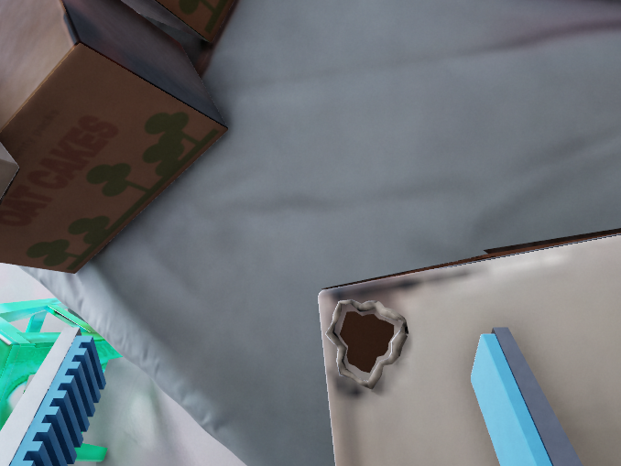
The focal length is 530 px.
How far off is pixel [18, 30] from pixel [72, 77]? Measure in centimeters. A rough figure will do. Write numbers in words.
Seven centimetres.
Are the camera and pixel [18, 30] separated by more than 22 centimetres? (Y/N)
Y.
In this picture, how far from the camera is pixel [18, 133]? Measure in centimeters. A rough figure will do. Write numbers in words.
Thirty-nine centimetres.
